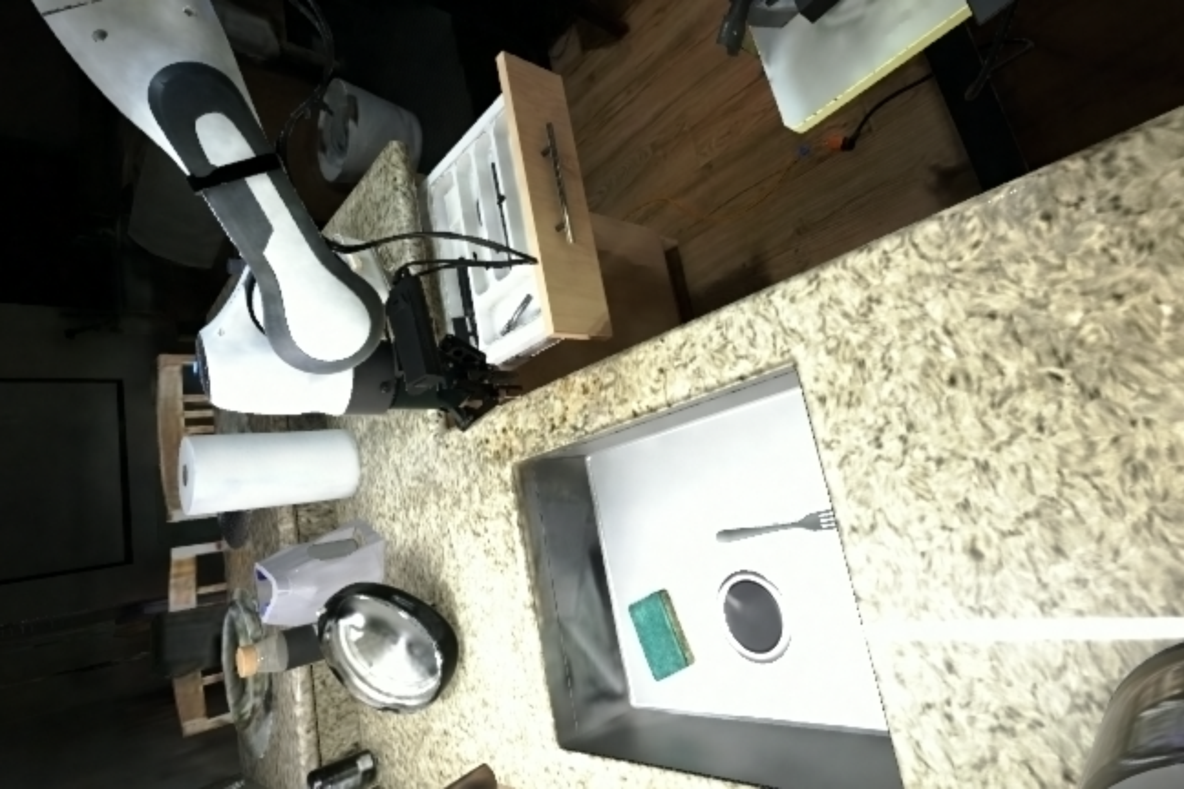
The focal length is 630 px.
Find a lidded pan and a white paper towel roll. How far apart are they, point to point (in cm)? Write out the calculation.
Lidded pan: at (391, 631), depth ~ 105.1 cm
White paper towel roll: at (214, 488), depth ~ 111.0 cm
Gap in the image plane ~ 40.5 cm
Depth gap = 111.0 - 105.1 = 5.9 cm
Distance = sqrt(gap in the image plane**2 + depth gap**2) = sqrt(40.5**2 + 5.9**2) = 40.9 cm
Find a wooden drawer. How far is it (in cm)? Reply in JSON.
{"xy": [569, 293], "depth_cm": 93.6}
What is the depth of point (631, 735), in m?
0.824
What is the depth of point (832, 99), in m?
0.684
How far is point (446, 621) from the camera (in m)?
0.991
